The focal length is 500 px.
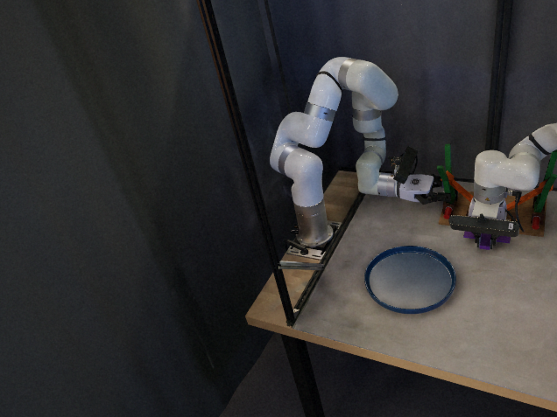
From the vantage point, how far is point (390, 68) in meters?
1.81

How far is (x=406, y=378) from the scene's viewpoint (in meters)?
2.08

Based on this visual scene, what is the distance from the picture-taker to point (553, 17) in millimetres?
1503

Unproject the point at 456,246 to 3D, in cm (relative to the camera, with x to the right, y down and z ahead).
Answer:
(53.9, 11.4, 151.4)

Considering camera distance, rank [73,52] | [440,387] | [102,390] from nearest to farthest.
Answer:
[73,52], [102,390], [440,387]

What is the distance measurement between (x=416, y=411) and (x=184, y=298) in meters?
1.01

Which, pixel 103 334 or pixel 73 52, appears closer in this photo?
pixel 73 52

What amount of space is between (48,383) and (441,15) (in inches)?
63.80

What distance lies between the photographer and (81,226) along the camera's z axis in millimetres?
1356

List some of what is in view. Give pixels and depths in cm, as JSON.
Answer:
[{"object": "blue round tray", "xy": [407, 275], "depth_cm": 144.3}]

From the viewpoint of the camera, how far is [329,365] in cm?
220.3

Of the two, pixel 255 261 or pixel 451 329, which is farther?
pixel 255 261

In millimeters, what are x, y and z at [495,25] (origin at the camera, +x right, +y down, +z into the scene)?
(673, -568, 1556)

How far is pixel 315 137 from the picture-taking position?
4.722 feet

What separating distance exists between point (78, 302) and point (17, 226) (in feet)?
0.97

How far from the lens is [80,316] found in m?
1.41

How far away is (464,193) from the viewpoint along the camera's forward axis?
5.213 ft

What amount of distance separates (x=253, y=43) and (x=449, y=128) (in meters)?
0.80
